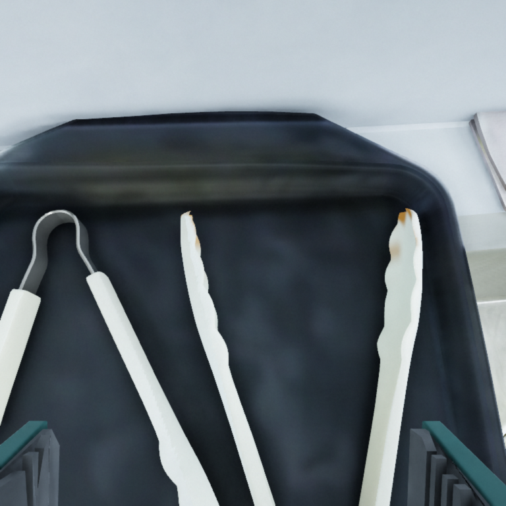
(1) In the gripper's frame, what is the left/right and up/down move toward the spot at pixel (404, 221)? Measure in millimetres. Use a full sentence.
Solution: The sideways and vertical offset from the gripper's axis to the spot at pixel (404, 221) is 90 millimetres right and 56 millimetres up.
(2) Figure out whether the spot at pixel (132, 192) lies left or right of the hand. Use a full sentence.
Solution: To grasp the spot at pixel (132, 192), the jaws have to slide left.
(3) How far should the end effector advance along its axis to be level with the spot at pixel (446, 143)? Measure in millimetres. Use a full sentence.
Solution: Moving straight along its axis, the tool tip reaches the level of the spot at pixel (446, 143) after 176 millimetres.
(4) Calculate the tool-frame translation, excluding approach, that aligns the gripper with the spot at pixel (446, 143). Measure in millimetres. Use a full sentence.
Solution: The in-plane displacement from the gripper axis to the spot at pixel (446, 143) amounts to 136 millimetres right and 108 millimetres up.
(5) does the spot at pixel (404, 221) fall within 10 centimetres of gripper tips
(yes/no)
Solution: No.
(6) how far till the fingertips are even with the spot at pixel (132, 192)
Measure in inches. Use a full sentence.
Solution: The fingertips would draw level with the spot at pixel (132, 192) after a forward move of 5.6 inches.
